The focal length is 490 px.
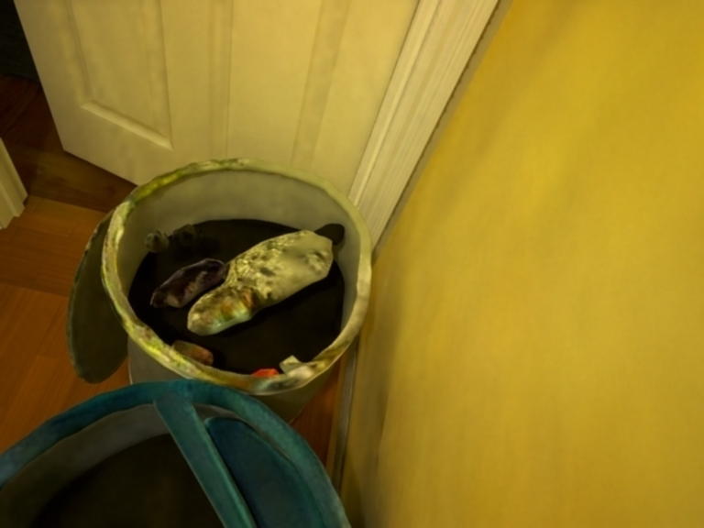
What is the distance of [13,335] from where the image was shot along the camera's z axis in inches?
43.53

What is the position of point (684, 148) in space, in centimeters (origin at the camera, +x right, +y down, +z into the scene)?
(19.2, -6.6, 28.5)

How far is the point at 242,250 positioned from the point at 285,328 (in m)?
0.202

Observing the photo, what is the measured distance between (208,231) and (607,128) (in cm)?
78.6

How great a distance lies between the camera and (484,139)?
0.623 meters

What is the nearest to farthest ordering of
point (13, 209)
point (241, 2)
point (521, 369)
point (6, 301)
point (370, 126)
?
point (521, 369) → point (241, 2) → point (370, 126) → point (6, 301) → point (13, 209)

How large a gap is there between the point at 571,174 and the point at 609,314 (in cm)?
13.5

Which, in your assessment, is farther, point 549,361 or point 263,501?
point 263,501

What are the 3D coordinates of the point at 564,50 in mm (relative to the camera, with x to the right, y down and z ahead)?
(199, -200, 464)

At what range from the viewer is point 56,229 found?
1264 millimetres

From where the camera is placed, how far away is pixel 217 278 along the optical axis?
835 mm

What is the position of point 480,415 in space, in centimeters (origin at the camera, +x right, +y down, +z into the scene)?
(11.9, 14.0, 45.6)

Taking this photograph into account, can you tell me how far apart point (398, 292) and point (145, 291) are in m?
0.468

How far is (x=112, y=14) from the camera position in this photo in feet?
3.154

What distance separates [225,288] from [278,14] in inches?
18.42

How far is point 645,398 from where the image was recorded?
270 mm

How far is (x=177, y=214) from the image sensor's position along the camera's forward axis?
95.9 cm

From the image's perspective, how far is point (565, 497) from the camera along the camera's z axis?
31.6cm

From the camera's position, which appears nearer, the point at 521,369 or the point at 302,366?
the point at 521,369

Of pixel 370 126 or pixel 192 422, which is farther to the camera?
pixel 370 126

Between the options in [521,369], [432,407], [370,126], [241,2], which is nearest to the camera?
[521,369]

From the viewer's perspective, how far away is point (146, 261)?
95.3 centimetres

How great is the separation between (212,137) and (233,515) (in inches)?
32.44
